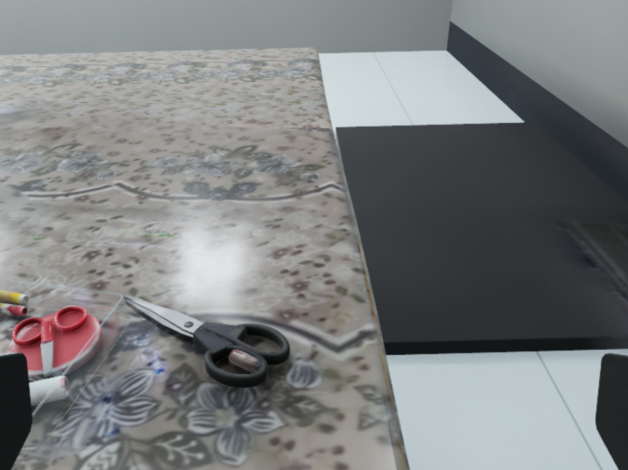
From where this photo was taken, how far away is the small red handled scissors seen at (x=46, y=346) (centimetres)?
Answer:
27.1 cm
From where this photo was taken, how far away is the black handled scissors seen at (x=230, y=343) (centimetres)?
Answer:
27.6 cm
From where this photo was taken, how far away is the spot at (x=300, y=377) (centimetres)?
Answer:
26.8 cm
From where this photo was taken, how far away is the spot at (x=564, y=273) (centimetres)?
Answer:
141.1 cm
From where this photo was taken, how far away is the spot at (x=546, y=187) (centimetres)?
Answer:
181.2 cm
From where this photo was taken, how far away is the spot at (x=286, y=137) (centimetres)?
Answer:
53.1 cm
